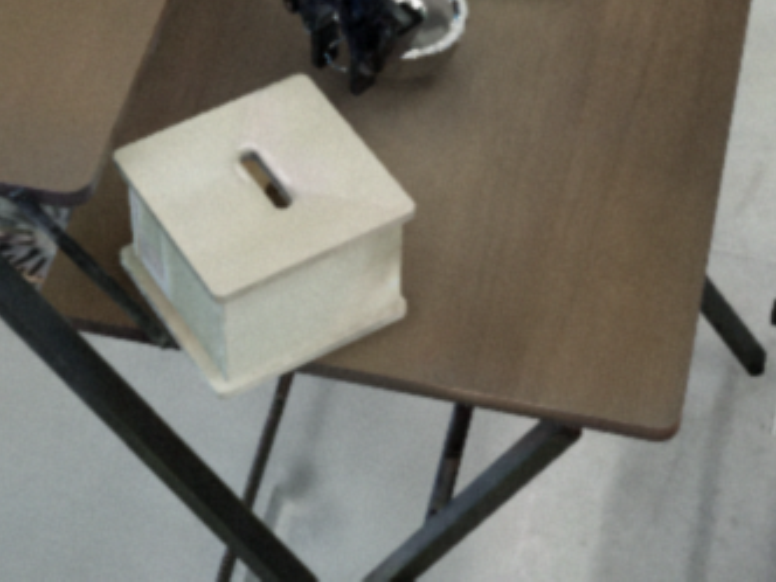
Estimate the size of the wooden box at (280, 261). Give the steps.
Actual size ≈ 18.2 cm
Edges: (210, 111), (324, 355)
Apparent size = √((324 − 210)² + (355 − 111)²) = 269 px
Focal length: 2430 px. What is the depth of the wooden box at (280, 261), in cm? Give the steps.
Distance = focal length × actual size / apparent size = 2430 × 18.2 / 269 = 164.4 cm
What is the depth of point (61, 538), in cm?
238.7
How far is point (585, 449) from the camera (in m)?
2.45
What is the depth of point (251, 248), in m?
1.57
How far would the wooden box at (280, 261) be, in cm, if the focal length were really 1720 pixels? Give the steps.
Distance = focal length × actual size / apparent size = 1720 × 18.2 / 269 = 116.4 cm
